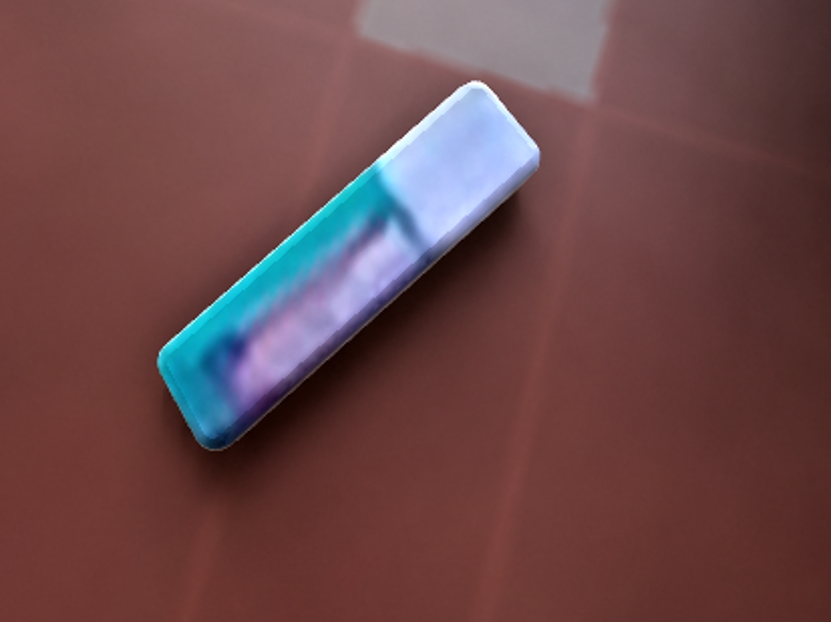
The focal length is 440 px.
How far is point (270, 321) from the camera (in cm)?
9.5
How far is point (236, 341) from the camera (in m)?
0.094
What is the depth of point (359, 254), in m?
0.097
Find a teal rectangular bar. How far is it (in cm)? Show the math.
Location: (222, 403)
Opposite edges: (181, 410), (514, 118)
Size in pixels = √((514 - 181)² + (410 - 118)²) = 443 px
True size ≈ 9.9 cm
Distance from the camera = focal length × true size / size in pixels = 440 × 9.9 / 443 = 9.8 cm
